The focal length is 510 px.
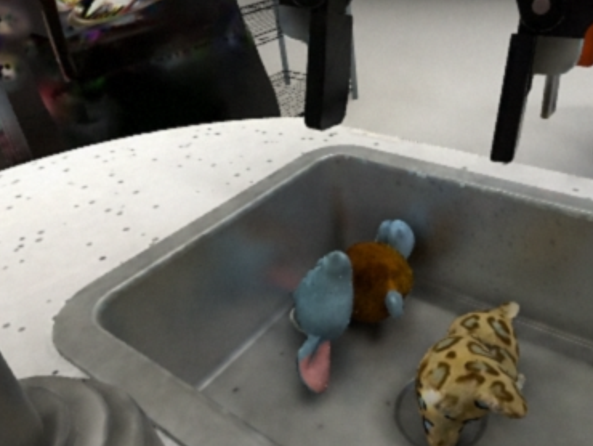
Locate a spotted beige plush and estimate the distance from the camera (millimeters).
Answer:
(447, 401), 197 millimeters

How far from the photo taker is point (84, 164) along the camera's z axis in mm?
339

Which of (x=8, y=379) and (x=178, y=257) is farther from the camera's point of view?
(x=178, y=257)

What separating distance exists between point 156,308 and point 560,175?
207 millimetres

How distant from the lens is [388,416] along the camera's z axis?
9.12 inches

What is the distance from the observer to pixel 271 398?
0.25 m

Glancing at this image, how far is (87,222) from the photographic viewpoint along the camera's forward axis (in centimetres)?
27.7

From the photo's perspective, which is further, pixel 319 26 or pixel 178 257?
pixel 178 257

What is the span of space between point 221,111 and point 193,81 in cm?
9.5

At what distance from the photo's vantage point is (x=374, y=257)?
0.27 meters

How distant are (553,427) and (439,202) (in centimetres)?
11.7

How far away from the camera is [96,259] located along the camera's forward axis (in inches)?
9.74

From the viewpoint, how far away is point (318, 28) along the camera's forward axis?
6.08 inches

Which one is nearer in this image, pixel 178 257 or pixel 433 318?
pixel 178 257

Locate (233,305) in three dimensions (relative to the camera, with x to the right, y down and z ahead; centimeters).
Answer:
(-3.0, 4.0, 27.0)

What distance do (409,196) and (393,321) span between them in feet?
0.23

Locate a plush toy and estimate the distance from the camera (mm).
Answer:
(374, 275), 265 mm

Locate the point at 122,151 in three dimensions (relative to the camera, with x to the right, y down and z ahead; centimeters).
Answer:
(-11.1, -4.8, 34.9)

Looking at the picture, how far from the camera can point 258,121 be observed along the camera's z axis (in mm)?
366
